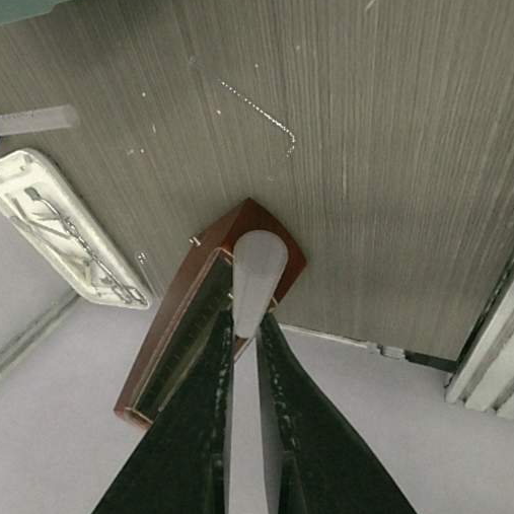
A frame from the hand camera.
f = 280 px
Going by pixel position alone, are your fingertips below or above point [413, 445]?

The fingertips appear above point [413, 445] in the photo.

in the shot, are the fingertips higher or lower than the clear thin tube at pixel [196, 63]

The fingertips are lower in the shot.

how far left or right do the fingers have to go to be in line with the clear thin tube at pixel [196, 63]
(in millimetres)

34 millimetres left or so.

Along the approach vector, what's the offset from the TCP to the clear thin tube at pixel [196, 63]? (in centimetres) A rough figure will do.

Estimated 15 centimetres.

